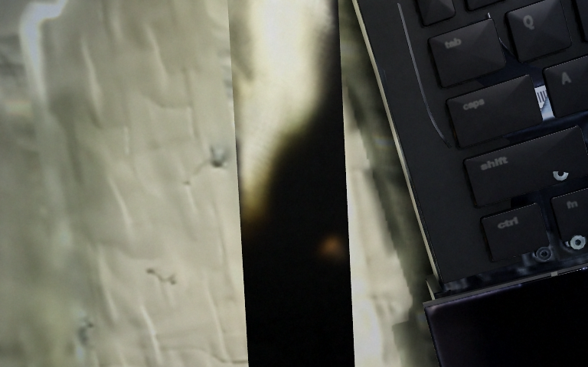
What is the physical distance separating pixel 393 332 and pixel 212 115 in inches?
4.09

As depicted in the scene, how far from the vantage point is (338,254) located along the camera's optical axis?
9.1 centimetres

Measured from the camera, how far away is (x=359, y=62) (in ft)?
0.700

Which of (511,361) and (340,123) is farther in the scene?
(511,361)

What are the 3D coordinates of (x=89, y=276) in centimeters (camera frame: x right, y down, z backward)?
(-7.8, 3.6, -23.2)

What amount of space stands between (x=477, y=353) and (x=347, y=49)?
0.112 meters

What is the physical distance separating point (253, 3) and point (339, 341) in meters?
0.053

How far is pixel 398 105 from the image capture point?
0.195 metres

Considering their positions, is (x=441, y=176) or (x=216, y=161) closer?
(x=441, y=176)

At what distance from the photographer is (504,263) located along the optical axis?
200mm

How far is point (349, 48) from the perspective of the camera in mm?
212

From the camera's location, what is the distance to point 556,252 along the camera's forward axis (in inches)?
7.75

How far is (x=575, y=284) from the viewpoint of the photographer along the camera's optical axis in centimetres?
19.7

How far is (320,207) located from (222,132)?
0.134m

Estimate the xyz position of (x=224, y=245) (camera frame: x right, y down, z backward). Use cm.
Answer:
(-2.6, 2.3, -22.7)

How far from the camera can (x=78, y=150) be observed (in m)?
0.224

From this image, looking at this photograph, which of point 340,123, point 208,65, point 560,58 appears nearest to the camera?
point 340,123
